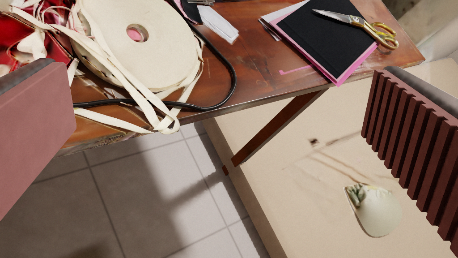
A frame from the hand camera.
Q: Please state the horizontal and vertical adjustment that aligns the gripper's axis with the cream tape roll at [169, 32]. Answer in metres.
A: 0.073 metres left; 0.064 metres down
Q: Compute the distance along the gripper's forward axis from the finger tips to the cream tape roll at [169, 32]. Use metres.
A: 0.420 metres
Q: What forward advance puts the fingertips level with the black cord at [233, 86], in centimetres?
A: 39.8 centimetres
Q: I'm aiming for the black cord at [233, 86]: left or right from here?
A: right
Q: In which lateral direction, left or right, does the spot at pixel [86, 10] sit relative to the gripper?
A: left
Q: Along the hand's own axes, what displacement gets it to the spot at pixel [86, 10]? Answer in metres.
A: 0.172 metres left; 0.029 metres down; 0.378 metres forward
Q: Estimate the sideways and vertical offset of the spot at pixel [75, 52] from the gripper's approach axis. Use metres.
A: 0.177 metres left; 0.071 metres down
